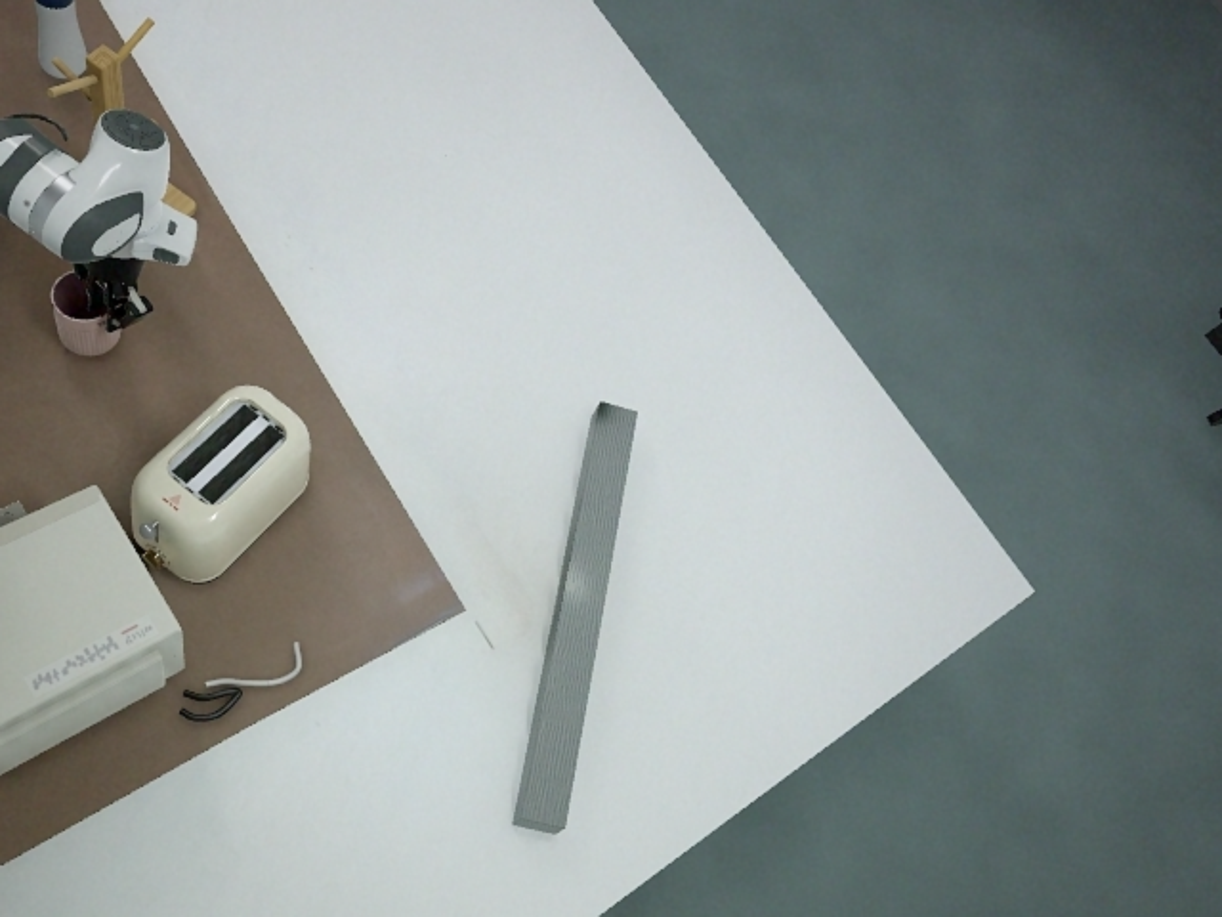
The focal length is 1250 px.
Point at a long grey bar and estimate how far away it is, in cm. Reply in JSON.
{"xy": [550, 810], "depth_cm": 159.7}
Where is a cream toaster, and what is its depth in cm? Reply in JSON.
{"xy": [256, 449], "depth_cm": 163.0}
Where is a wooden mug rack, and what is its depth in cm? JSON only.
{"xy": [104, 90], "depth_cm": 157.5}
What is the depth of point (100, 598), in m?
1.41
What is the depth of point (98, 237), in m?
1.36
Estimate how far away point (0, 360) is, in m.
1.69
